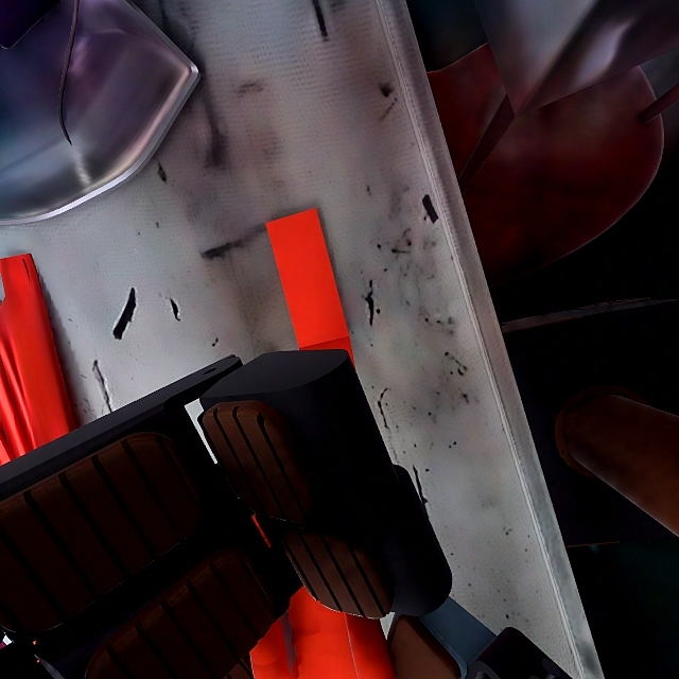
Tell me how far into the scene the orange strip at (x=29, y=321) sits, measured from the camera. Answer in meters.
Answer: 0.255 m.
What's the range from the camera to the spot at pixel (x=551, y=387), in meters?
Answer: 0.738 m.
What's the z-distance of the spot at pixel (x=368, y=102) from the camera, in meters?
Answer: 0.235 m.
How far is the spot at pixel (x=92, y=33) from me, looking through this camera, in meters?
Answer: 0.206 m.
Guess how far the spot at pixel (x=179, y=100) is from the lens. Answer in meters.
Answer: 0.240 m.
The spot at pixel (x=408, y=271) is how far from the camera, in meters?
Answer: 0.239 m.
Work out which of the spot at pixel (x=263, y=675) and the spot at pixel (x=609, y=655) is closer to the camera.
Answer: The spot at pixel (x=263, y=675).
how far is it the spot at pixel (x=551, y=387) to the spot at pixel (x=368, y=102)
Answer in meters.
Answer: 0.698 m.
